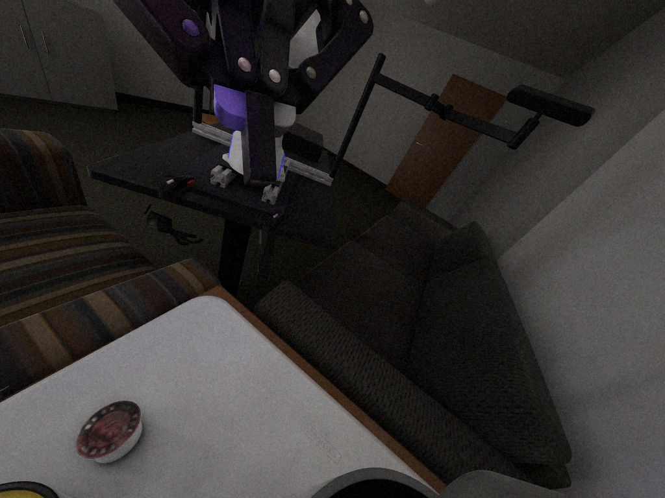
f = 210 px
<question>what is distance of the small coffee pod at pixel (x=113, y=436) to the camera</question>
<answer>8.1 inches or so.</answer>
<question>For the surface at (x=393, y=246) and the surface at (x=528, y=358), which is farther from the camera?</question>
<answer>The farther one is the surface at (x=393, y=246).</answer>
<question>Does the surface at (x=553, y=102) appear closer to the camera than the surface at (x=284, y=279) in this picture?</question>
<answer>Yes.</answer>
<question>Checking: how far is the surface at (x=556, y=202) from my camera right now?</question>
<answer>I'd estimate 45.7 inches.</answer>
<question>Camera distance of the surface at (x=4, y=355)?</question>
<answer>It's roughly 11.0 inches from the lens.</answer>
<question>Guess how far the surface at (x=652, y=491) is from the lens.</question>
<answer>It's about 13.9 inches away.</answer>
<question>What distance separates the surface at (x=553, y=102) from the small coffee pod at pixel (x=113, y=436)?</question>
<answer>Around 36.4 inches.</answer>
